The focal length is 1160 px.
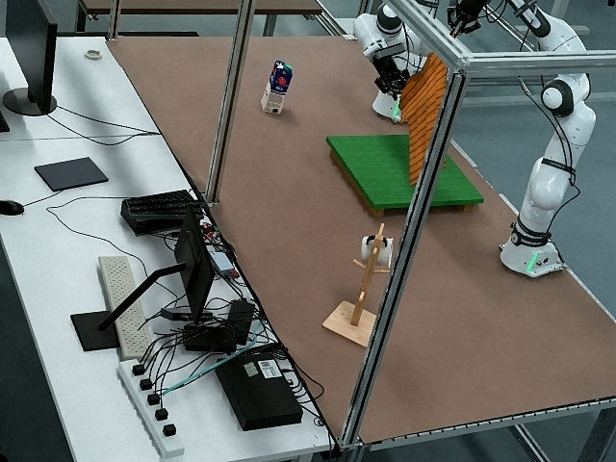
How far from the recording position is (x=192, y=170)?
165.25 inches

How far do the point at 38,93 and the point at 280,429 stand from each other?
5.265 ft

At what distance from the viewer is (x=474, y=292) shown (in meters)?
3.943

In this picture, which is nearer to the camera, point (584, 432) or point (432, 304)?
point (432, 304)

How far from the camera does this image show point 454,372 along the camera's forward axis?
3.574 metres

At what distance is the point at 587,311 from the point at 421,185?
1471mm

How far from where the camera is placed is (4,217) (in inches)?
148.22

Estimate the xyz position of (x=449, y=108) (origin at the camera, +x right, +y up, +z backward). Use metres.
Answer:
(0.317, 0.275, -2.612)

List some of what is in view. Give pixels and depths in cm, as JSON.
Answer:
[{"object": "dark rectangular slab", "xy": [83, 171], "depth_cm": 404.8}, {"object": "wooden cup rack", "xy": [346, 326], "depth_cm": 363.3}]

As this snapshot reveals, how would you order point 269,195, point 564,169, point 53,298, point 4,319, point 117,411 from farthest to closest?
1. point 4,319
2. point 269,195
3. point 564,169
4. point 53,298
5. point 117,411

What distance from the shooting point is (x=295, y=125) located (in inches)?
182.33

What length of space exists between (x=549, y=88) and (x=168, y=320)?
1.405 meters

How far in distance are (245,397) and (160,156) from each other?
1307mm

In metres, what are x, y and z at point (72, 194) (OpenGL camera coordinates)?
(-0.798, 0.122, -3.943)

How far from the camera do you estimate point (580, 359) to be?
3755 mm

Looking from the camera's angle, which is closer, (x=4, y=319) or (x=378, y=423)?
(x=378, y=423)

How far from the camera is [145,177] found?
412.0cm

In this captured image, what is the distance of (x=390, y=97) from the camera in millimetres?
4775
